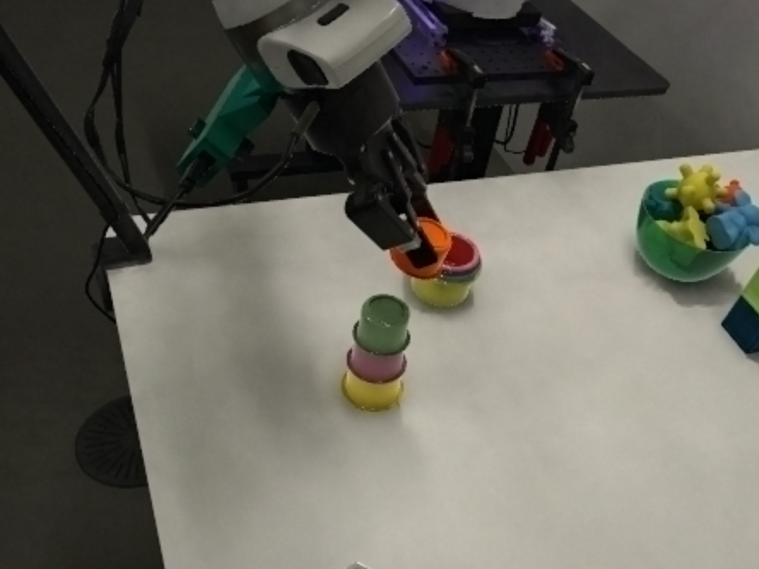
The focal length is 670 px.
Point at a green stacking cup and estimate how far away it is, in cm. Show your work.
Position in the image: (388, 330)
Opposite edges: (381, 294), (381, 356)
Apparent span = 356 - 294 = 62 px
True span ≈ 5.8 cm
Depth = focal length * true span / apparent span = 670 * 5.8 / 62 = 62.7 cm
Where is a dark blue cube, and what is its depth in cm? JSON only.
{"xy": [758, 340], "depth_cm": 81.8}
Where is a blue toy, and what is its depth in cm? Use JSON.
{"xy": [720, 233], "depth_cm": 83.0}
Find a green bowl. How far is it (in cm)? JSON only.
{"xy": [650, 238], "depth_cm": 86.8}
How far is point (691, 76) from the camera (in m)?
1.466
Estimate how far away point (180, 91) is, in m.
2.135
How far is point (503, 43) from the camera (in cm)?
104.6
